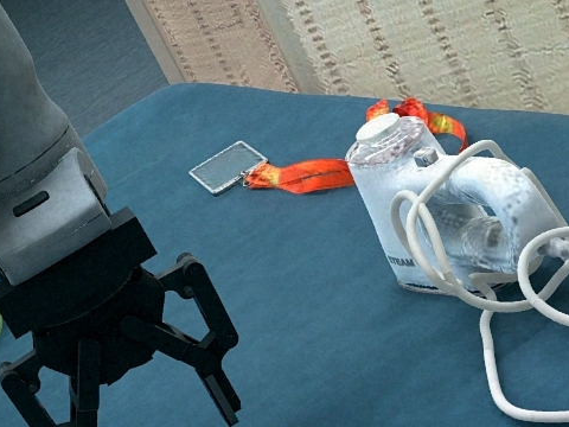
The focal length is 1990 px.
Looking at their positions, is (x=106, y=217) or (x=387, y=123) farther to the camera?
(x=387, y=123)

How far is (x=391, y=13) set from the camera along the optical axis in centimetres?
196.4

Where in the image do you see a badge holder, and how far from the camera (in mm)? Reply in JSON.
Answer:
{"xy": [234, 157], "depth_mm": 1732}

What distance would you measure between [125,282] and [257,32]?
4.224ft

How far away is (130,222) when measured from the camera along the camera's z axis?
108.7cm

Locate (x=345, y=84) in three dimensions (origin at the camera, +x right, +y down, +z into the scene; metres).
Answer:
(0.062, -0.131, 2.027)

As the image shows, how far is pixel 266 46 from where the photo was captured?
2.412m

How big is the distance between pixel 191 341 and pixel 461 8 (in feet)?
2.653

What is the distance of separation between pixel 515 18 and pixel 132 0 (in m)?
0.730

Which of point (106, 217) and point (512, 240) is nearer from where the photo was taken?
point (106, 217)

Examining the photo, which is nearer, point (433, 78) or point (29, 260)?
point (29, 260)

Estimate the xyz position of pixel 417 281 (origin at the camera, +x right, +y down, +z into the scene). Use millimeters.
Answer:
(87, 44, 1301)

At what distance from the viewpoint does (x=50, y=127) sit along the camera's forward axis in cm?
111.3

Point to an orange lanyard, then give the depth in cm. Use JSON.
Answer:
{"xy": [341, 178], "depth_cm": 154.3}

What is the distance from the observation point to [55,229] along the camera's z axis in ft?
3.502

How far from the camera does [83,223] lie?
1070 mm

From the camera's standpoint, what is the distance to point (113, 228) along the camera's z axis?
42.82 inches

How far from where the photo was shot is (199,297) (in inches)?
46.38

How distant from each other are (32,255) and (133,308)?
0.118 m
